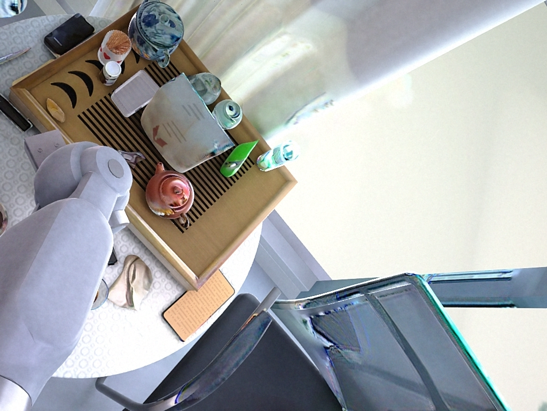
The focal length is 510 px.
What's the z-distance of the phone located at 190,307 from the camera? Give it in mm. Answer in a sentence. -> The estimated depth of the phone located at 190,307 from the camera is 1007 mm.
Is pixel 208,344 in excess of 3000 mm from the lens? -> no
Tell me the distance from the viewpoint to the tea pouch located at 173,112. Give it in mm. Answer in a sentence. -> The tea pouch located at 173,112 lies at roughly 855 mm from the camera.
What is the distance between the phone located at 190,307 and the clear plastic box located at 139,97, measured point to point? Give it in mm. Answer in a sentence. -> The segment joining the phone located at 190,307 and the clear plastic box located at 139,97 has a length of 411 mm.
how much further is the clear plastic box located at 139,97 than pixel 96,280 from the cam
Give it in mm. Answer in a sentence. -> The depth offset of the clear plastic box located at 139,97 relative to pixel 96,280 is 485 mm.
